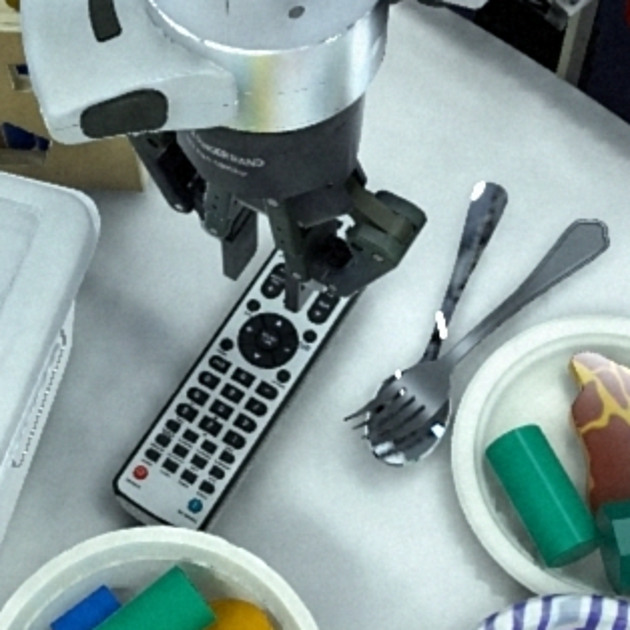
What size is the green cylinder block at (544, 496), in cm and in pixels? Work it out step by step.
True size ≈ 6.4 cm
Endpoints: (508, 431), (579, 559)
Size in the image = √((579 - 508)² + (559 - 431)²) = 146 px
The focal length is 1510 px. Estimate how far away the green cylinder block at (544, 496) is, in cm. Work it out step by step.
Depth = focal length × true size / size in the image = 1510 × 6.4 / 146 = 66.2 cm
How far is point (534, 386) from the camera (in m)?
0.743
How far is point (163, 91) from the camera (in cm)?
51.4
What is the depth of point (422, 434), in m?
0.730
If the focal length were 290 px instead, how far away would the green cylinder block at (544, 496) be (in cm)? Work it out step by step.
Depth = focal length × true size / size in the image = 290 × 6.4 / 146 = 12.7 cm
